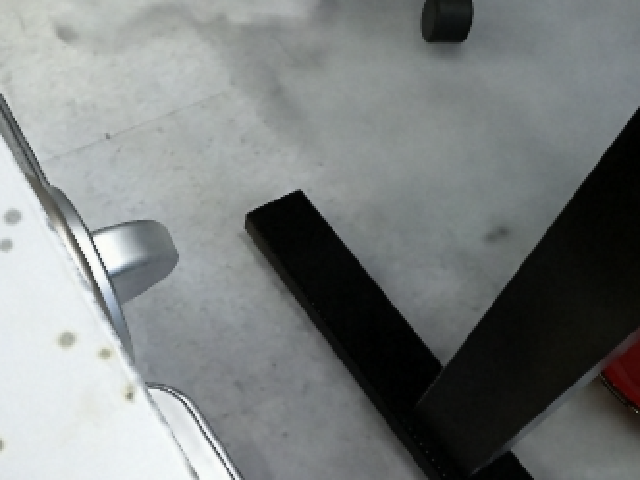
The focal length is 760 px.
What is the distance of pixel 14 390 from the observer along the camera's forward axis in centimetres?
10.3

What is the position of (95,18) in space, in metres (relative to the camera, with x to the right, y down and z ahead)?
(-0.290, -0.287, 0.966)

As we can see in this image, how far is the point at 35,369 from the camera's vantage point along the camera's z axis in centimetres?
10.6

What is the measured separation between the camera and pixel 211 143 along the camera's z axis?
87.8 centimetres

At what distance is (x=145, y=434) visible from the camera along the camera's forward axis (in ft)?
0.339

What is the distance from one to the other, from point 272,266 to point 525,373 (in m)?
0.319

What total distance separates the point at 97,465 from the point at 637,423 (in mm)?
758

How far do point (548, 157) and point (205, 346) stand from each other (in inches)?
18.74

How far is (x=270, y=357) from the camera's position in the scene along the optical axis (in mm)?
738

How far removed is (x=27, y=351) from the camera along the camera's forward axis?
0.107 meters

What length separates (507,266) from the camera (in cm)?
84.8

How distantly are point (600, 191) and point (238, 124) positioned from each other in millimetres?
552

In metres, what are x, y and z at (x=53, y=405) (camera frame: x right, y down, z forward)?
(-0.038, 0.024, 0.103)

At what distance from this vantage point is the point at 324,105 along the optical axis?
0.941 m

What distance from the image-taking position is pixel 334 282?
2.483ft

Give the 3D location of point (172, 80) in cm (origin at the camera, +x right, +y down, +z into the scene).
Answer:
(-18.1, -19.6, 92.6)

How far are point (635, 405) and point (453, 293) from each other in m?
0.192

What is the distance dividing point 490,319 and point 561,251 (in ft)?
0.312
